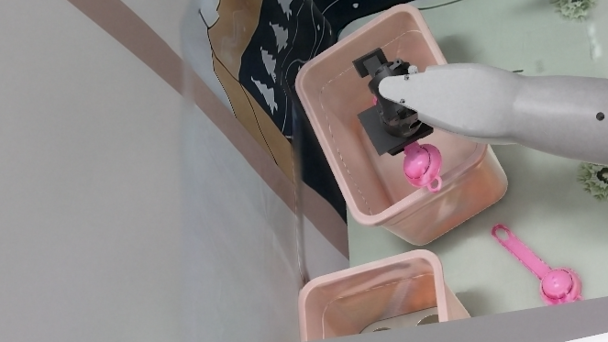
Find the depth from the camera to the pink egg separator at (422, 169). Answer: 2.12 m.
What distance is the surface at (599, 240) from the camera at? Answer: 2.23 m.
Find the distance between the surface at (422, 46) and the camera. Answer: 2.42 m.
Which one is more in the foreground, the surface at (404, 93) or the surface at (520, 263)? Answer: The surface at (404, 93).
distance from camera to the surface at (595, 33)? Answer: 2.37 m.
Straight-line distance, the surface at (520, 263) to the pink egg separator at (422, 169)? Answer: 0.26 m.
